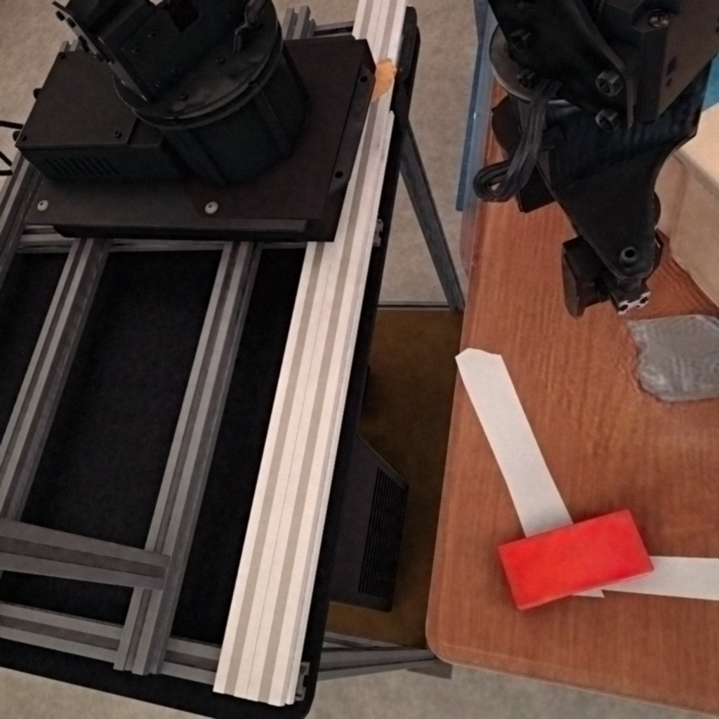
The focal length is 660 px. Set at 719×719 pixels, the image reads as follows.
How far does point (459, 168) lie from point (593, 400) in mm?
977

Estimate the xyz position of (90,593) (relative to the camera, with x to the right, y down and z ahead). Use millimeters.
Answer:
(-173, 150, 423)

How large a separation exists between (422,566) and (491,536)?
0.52m

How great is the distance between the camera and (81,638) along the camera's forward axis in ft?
1.31

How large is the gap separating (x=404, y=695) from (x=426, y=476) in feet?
1.06

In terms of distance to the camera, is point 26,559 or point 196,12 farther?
point 196,12

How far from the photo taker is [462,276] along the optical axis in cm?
115.2

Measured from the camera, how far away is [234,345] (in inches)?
17.09

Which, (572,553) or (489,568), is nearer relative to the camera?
(572,553)

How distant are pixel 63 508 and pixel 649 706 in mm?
767

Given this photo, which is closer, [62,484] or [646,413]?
[646,413]

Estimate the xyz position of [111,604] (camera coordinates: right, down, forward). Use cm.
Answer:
(-15.7, 15.5, 41.6)

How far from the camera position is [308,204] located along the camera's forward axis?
40.9 cm

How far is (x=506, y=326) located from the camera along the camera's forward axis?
0.38 metres

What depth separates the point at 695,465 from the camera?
32.0 centimetres

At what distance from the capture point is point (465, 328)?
0.39m

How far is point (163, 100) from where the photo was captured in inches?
14.80
